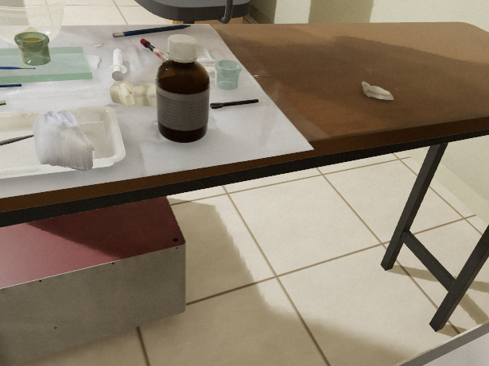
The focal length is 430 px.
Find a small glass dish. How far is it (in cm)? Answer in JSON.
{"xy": [36, 55], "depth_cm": 51.4}
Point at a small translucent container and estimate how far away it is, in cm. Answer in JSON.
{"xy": [223, 81], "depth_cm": 56.5}
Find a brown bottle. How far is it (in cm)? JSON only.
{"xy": [190, 101], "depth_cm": 42.7}
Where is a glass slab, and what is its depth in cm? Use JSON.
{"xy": [69, 57], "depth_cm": 55.2}
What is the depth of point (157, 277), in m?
0.988
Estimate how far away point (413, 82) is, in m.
0.701
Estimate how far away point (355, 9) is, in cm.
216.3
